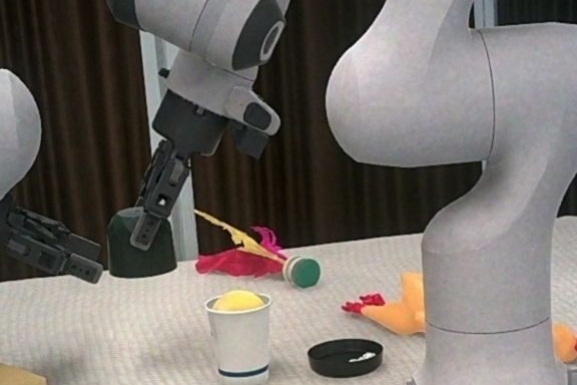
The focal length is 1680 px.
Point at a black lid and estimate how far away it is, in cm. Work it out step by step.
Pixel: (336, 365)
Opposite edges: (308, 358), (382, 358)
Apparent size = 382 - 308 = 74 px
Physical size: about 7.9 cm
Depth = focal length * physical size / apparent size = 1680 * 7.9 / 74 = 179.4 cm
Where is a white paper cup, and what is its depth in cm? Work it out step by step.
Pixel: (247, 357)
Opposite edges: (213, 342), (269, 338)
Apparent size = sqrt((269 - 213)^2 + (342 - 338)^2) = 56 px
Physical size: about 5.9 cm
Depth = focal length * physical size / apparent size = 1680 * 5.9 / 56 = 177.0 cm
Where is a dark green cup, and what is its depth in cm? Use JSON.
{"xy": [158, 262], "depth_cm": 183.2}
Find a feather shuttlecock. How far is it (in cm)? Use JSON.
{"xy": [233, 261], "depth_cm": 221.1}
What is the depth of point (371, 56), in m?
1.36
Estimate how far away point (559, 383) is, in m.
1.43
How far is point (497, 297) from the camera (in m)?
1.40
